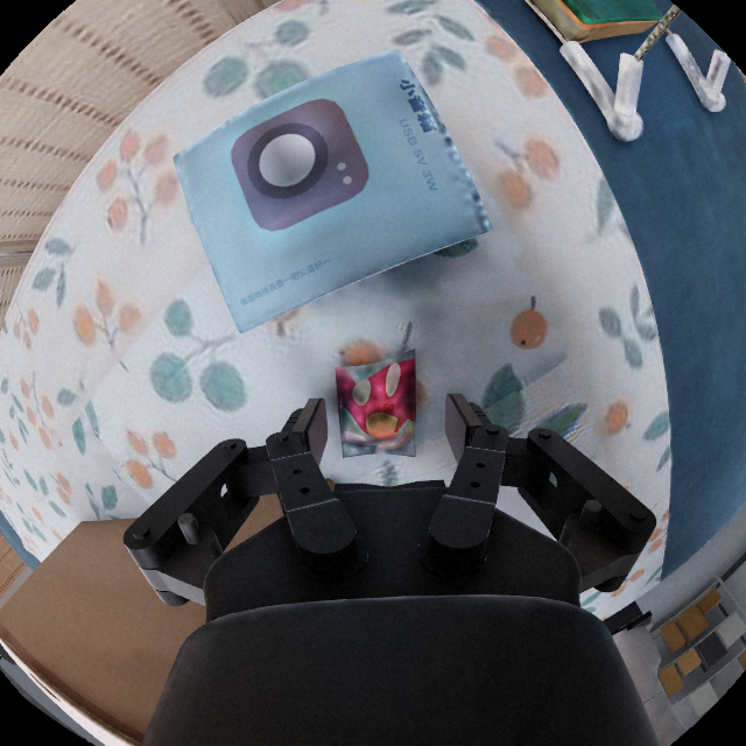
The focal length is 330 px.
From the viewpoint of this photo, the small blue box at x=311, y=224 is 9 cm away.
The span of the small candy packet from edge to edge is 4 cm.
Along the camera's viewing axis, the metal wire stand is 11 cm out.
